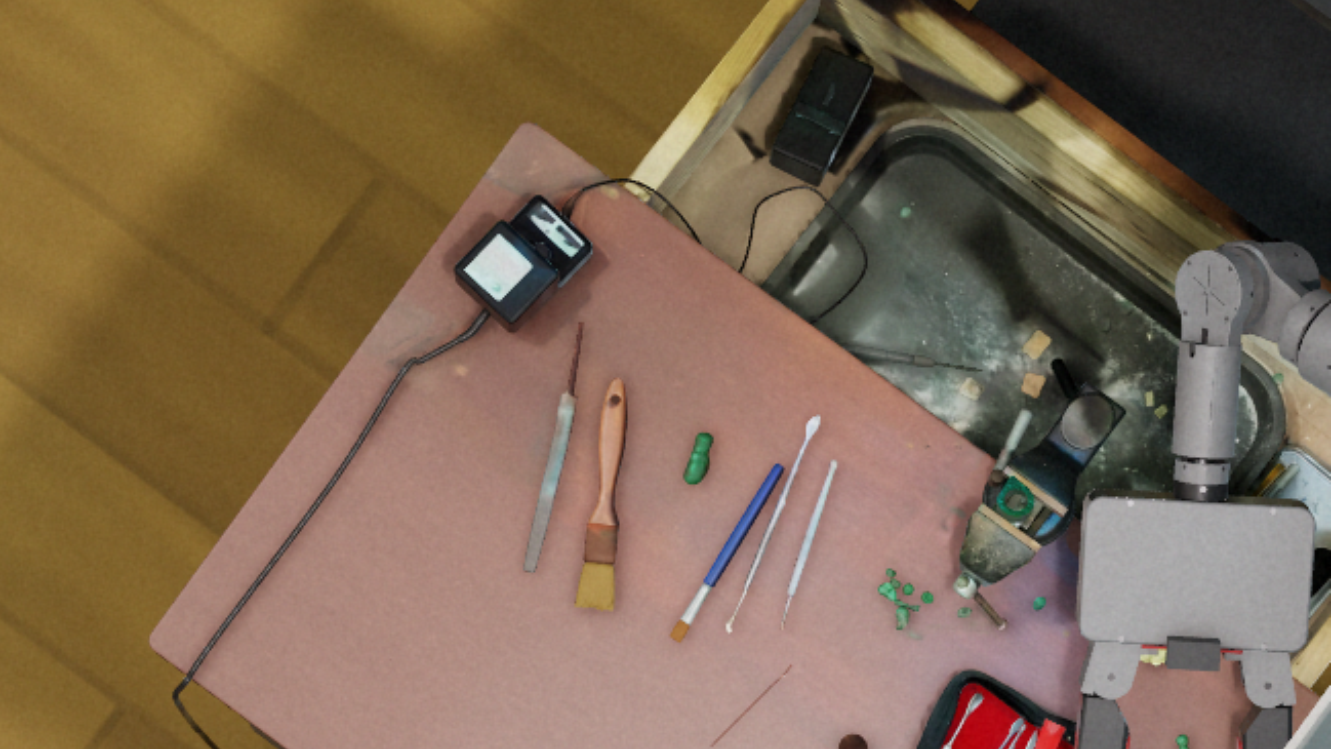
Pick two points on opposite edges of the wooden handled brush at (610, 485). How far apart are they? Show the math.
True size ≈ 18.3 cm
Edge pixels: (594, 607), (625, 385)
Size in the image = √((625 - 594)² + (607 - 385)²) = 224 px
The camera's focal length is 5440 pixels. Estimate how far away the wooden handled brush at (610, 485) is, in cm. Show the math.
Depth = focal length · true size / size in the image = 5440 · 18.3 / 224 = 444.4 cm
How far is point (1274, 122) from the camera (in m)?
4.967
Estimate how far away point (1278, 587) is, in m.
4.187
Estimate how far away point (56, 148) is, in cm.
536.9
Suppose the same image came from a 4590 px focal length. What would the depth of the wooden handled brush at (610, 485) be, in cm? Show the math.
Depth = focal length · true size / size in the image = 4590 · 18.3 / 224 = 375.0 cm
